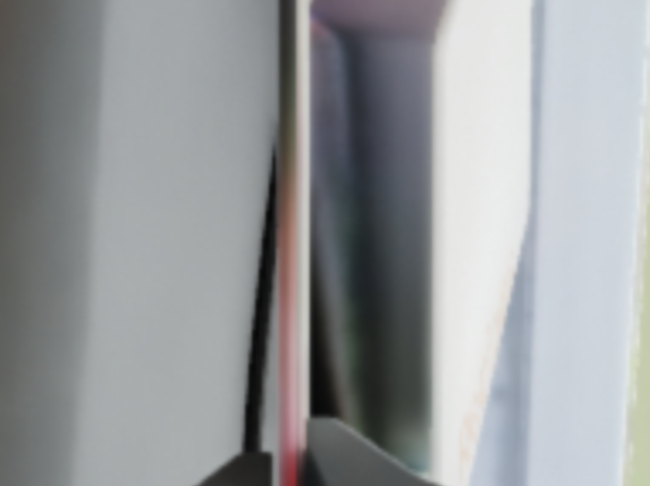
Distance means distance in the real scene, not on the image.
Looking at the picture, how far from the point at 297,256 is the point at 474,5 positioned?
42.4 cm

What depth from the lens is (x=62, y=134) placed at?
1.189 ft

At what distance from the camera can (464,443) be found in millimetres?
627

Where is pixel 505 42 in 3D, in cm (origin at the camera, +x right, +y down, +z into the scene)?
(5.6, -6.2, 64.8)

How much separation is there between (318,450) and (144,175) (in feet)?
0.88

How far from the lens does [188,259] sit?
452 mm

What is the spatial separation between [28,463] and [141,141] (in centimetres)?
7.9

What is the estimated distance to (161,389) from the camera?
43.9 cm

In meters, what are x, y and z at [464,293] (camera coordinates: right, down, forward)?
(0.040, 0.015, 0.599)

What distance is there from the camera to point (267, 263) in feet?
1.69

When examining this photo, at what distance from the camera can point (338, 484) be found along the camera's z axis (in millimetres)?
136

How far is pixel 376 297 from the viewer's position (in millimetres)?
559

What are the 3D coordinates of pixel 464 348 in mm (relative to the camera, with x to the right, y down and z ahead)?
(40, 31, 609)

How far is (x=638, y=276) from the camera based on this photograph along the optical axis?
1.43 m

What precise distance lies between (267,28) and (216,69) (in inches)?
1.90

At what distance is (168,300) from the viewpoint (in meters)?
0.44
